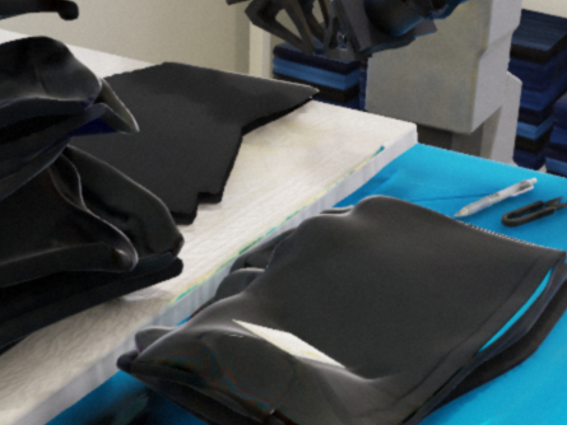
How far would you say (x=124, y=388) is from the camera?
914 millimetres

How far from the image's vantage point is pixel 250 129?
1319 mm

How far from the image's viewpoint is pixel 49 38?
900 mm

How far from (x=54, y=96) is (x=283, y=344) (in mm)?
234

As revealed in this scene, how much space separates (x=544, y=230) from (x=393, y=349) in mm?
330

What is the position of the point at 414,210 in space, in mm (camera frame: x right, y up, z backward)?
(124, 2, -1122)

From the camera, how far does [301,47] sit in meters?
1.267

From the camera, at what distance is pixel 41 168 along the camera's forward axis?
0.860 m

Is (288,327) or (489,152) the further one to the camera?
(489,152)

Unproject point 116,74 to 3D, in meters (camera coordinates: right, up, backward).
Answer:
(-0.194, 0.162, -1.429)

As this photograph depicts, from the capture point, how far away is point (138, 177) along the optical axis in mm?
1162

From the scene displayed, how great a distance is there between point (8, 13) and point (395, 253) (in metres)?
0.385

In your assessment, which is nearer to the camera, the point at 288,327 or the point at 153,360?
the point at 153,360

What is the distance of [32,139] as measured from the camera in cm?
83.8

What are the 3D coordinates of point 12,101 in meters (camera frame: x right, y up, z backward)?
(-0.178, 0.074, -0.815)

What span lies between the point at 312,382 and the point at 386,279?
0.714ft

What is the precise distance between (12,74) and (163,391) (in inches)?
9.63

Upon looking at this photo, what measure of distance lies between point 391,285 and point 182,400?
0.829ft

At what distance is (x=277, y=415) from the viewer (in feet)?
2.486

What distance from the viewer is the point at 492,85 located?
1.688 meters

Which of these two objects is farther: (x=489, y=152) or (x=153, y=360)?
(x=489, y=152)

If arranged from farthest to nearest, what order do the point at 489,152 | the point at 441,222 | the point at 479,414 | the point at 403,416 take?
the point at 489,152 > the point at 441,222 > the point at 479,414 > the point at 403,416

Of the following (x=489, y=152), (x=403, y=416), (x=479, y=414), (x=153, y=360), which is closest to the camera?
(x=153, y=360)
